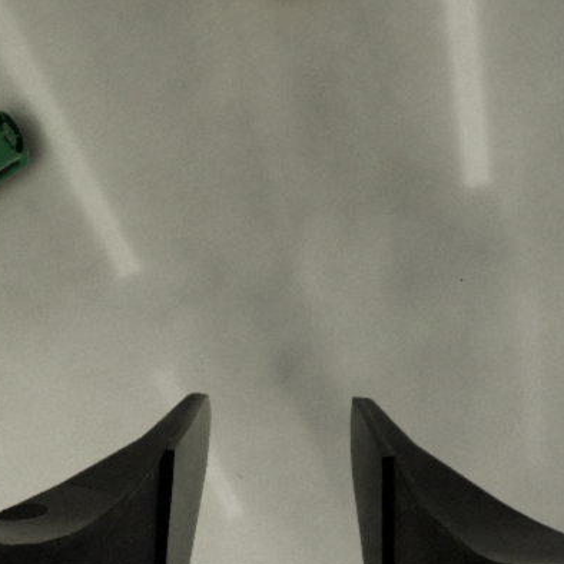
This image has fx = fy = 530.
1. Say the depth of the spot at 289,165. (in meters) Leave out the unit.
0.147
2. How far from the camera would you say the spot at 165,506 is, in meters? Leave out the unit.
0.100
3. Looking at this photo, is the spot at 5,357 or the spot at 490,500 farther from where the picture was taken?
spot at 5,357
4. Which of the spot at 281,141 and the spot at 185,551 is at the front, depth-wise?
spot at 185,551
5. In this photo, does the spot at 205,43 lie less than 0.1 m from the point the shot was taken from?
No.
